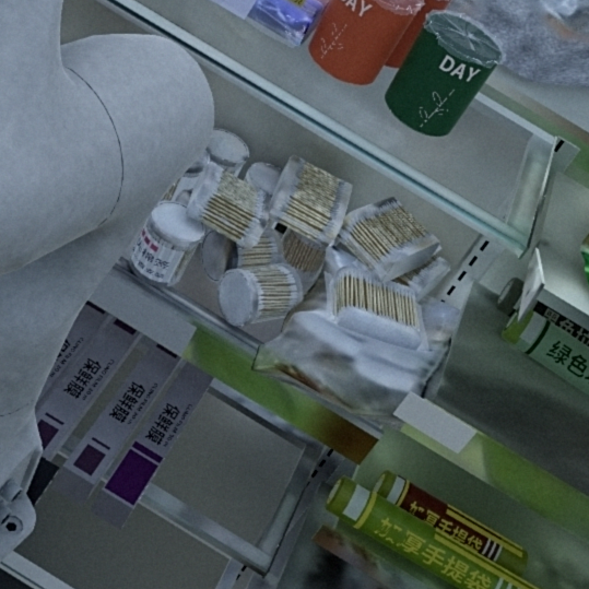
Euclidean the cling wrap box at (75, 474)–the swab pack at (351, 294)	14.6 in.
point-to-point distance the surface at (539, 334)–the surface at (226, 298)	13.3 in.
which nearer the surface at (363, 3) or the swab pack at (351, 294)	The surface at (363, 3).
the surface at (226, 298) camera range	42.8 in.
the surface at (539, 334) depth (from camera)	44.4 in.
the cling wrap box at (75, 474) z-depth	45.9 in.
